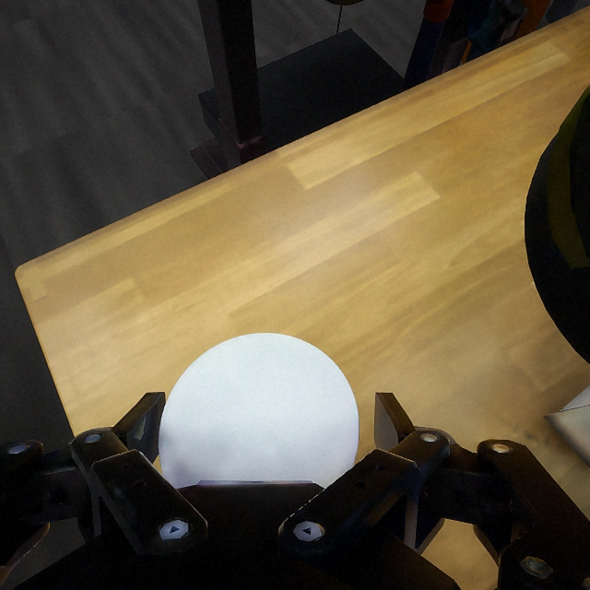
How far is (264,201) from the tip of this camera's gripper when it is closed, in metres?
0.156

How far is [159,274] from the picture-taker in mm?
266

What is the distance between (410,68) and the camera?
0.473 m

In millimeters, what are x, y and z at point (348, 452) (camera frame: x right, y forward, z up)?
(19, 144, -55)

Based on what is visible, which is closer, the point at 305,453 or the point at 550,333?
the point at 305,453

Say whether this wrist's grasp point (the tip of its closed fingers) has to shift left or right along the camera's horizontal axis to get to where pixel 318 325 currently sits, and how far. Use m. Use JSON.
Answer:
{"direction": "right", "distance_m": 0.024}

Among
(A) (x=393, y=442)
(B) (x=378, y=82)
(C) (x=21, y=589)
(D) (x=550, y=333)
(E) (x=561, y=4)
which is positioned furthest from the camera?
(B) (x=378, y=82)

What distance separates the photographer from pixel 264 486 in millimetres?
104

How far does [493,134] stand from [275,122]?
696 millimetres

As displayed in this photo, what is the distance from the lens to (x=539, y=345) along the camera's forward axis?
0.246 m

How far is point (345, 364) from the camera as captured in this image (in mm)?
241

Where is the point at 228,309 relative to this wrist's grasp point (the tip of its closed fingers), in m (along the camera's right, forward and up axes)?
(-0.031, 0.074, 0.038)

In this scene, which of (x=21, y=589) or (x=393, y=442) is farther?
(x=393, y=442)

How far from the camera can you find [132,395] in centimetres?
23.5

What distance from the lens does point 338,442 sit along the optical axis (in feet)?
0.478

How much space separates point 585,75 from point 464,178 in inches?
6.17

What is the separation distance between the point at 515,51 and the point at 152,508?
16.66 inches

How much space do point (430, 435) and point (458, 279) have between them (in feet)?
0.530

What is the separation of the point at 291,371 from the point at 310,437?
0.025 m

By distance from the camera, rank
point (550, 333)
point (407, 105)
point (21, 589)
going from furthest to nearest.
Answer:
point (407, 105) > point (550, 333) > point (21, 589)

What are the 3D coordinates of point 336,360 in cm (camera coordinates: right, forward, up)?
(2.4, 24.2, -3.9)

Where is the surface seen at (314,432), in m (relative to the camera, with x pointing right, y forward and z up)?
(0.007, 0.147, -0.049)

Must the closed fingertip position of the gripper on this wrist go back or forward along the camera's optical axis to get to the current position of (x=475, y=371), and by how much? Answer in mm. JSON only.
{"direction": "forward", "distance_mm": 58}

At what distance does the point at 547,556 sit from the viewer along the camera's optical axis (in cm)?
7.7

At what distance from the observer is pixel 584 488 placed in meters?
0.215

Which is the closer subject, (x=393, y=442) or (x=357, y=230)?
(x=393, y=442)

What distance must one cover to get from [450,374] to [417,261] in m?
0.075
